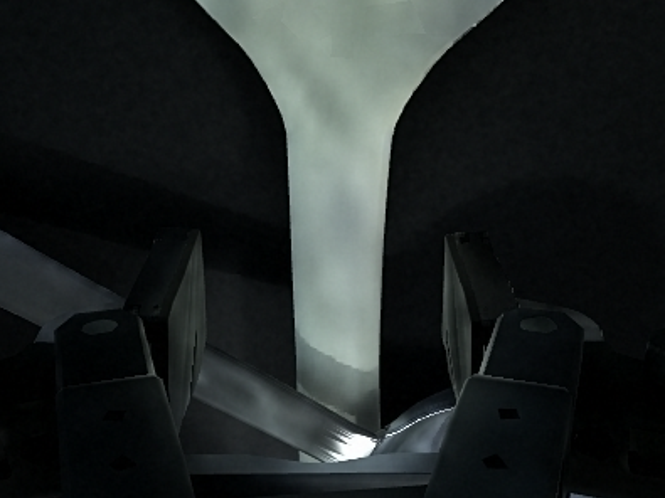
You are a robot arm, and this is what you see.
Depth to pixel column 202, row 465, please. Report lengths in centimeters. 10.9
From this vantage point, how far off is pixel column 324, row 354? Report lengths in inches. 9.0
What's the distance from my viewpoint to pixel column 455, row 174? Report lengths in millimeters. 233
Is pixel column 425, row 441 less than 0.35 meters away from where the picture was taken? yes
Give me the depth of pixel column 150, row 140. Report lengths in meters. 0.230
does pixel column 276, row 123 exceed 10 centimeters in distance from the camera yes
